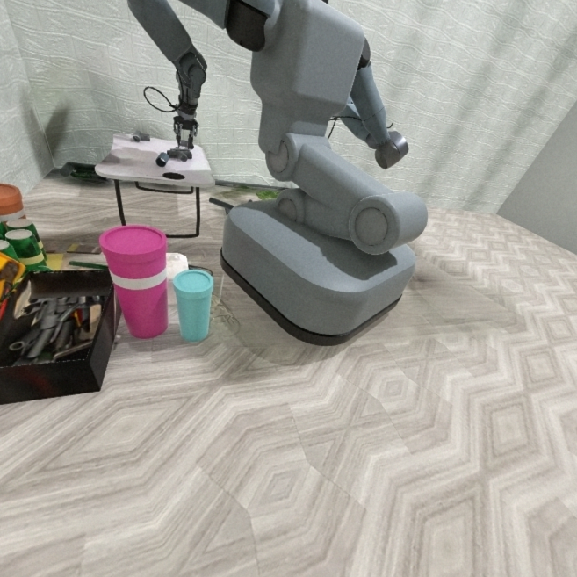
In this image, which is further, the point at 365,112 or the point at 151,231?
the point at 365,112

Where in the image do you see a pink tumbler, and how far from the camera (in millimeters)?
[148,308], 679 millimeters

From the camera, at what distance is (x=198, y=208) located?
3.722ft

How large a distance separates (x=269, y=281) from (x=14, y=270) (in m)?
0.626

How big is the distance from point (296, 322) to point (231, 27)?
2.443ft

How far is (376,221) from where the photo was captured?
685 mm

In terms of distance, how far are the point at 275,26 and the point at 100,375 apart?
3.040 feet

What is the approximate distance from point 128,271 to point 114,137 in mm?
1048

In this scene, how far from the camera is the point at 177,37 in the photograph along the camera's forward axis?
0.799 m

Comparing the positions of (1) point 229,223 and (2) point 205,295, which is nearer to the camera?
(2) point 205,295

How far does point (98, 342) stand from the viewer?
0.604 m

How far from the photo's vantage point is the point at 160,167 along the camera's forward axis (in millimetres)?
1079

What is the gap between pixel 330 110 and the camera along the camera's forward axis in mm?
857

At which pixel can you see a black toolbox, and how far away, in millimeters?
(18,351), 591 millimeters

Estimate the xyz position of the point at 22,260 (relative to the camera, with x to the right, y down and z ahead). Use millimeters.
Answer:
(-769, -82, 789)

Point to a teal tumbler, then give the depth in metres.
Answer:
(189, 309), 0.683 metres

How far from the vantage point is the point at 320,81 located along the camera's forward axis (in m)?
0.760

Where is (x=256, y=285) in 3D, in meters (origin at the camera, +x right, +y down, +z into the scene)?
(-0.101, -0.009, 0.843)

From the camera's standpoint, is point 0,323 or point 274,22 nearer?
point 0,323

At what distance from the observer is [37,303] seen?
70.0 cm
